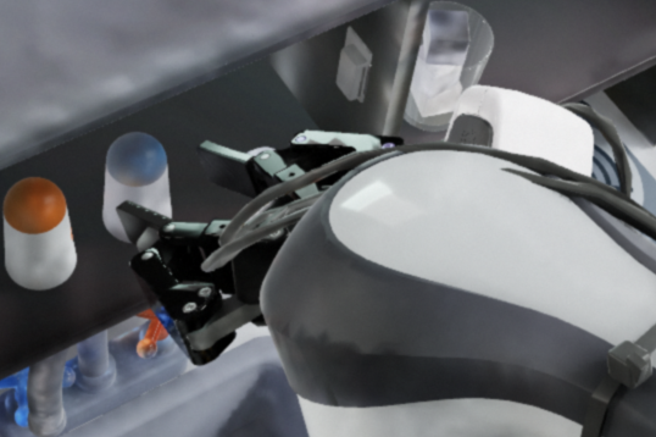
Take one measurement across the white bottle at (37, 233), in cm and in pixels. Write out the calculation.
Physical size ≈ 3.2 cm
Edges: (3, 235), (71, 232)
Size in the image = √((71 - 3)² + (235 - 232)²) = 68 px
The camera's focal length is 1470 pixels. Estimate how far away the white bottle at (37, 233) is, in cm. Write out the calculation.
Distance from the camera = focal length × physical size / size in the image = 1470 × 3.2 / 68 = 69.2 cm
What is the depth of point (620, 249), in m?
0.380
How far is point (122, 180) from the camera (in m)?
0.698
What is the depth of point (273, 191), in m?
0.460
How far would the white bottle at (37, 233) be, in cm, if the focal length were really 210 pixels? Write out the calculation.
Distance from the camera = focal length × physical size / size in the image = 210 × 3.2 / 68 = 9.9 cm
